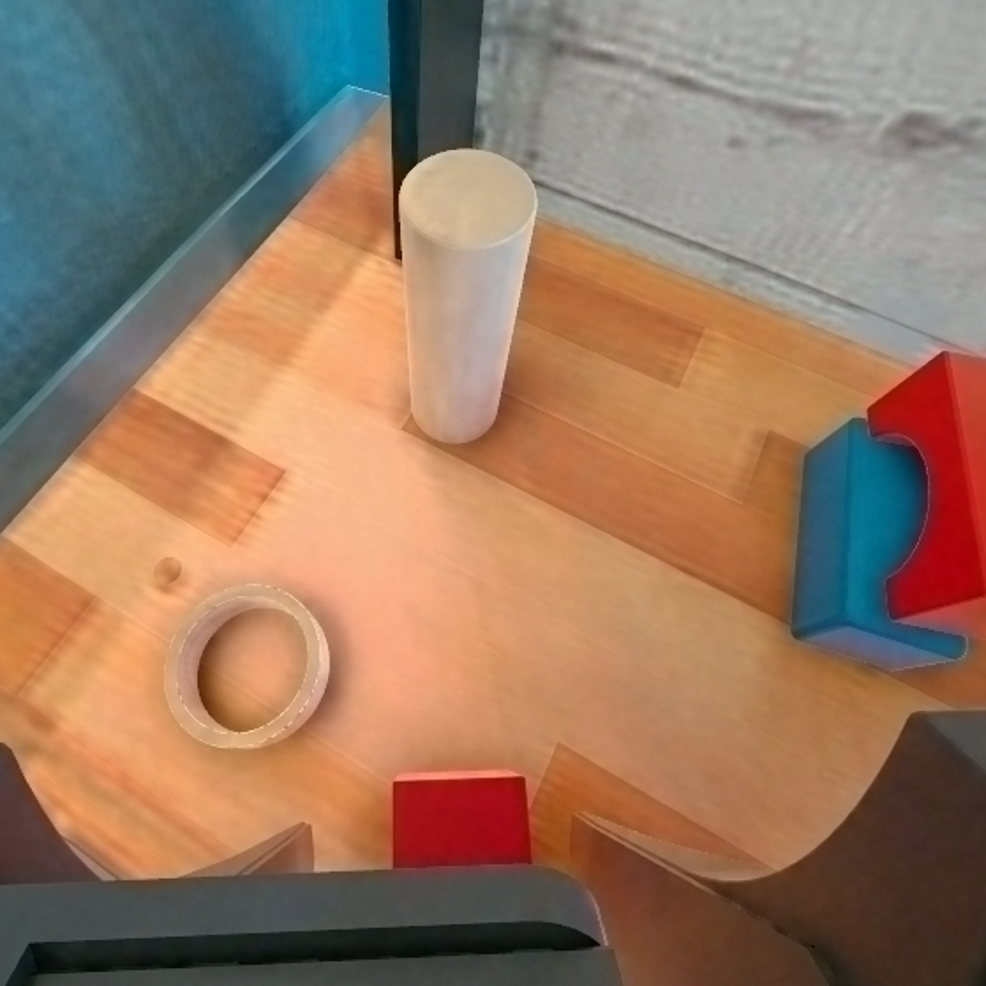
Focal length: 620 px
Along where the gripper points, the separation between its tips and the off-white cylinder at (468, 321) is 4.0 centimeters.
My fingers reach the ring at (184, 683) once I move 6.5 centimeters to the left, 1.8 centimeters up and 3.0 centimeters forward.
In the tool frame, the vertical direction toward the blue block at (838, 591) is up.
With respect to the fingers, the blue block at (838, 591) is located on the right.
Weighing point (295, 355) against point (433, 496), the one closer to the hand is point (433, 496).
